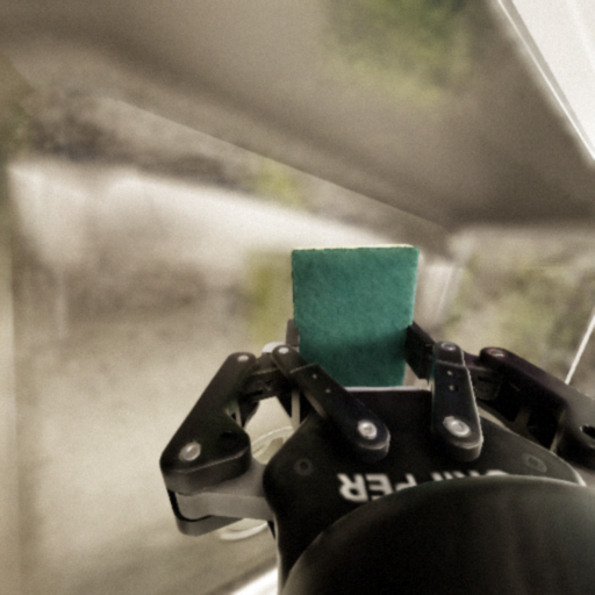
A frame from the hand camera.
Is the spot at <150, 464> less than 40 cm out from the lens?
yes

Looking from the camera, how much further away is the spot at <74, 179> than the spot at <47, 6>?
4.3 cm

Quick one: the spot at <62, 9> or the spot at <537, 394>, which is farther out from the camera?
the spot at <537, 394>

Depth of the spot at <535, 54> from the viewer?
6.9 cm

